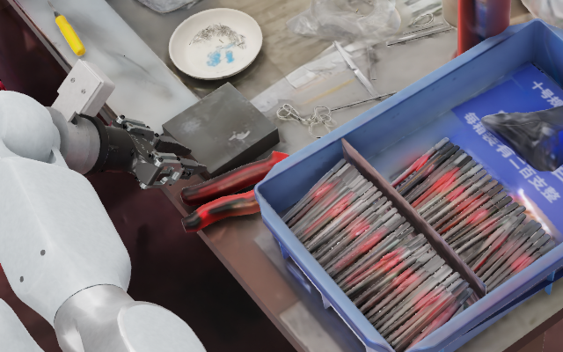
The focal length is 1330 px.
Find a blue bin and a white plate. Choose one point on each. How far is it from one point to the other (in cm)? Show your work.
Blue bin: at (435, 86), depth ≈ 157.5 cm
White plate: at (206, 60), depth ≈ 172.0 cm
Difference across the image ≈ 28.3 cm
Depth difference = 172.0 - 157.5 = 14.5 cm
Distance = √(difference across the image² + depth difference²) = √(28.3² + 14.5²) = 31.8 cm
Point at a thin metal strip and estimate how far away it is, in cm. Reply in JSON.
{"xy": [504, 251], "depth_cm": 147.8}
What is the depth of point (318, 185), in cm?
152.4
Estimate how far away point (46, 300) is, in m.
1.155
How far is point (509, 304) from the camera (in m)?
1.435
